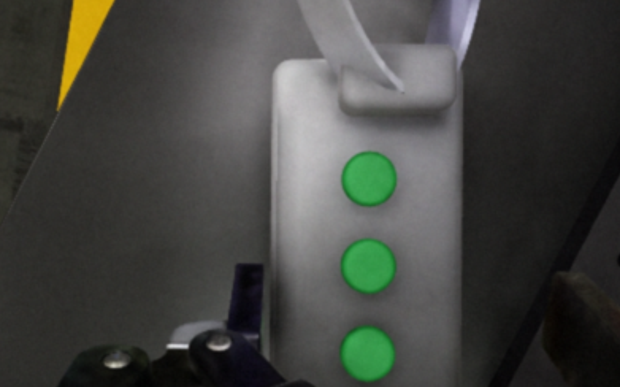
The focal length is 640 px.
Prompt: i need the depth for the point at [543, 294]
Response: Seen from the camera, the point at [543, 294] lies at a depth of 196 mm.

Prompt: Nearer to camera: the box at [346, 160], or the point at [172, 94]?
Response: In the depth comparison of the box at [346, 160] and the point at [172, 94], the closer one is the box at [346, 160].

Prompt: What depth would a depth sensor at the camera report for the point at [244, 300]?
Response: From the lens, the point at [244, 300] is about 138 mm away.

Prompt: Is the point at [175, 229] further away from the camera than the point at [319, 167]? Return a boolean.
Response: True

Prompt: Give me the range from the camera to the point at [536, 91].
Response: The distance between the lens and the point at [536, 91] is 204 mm.

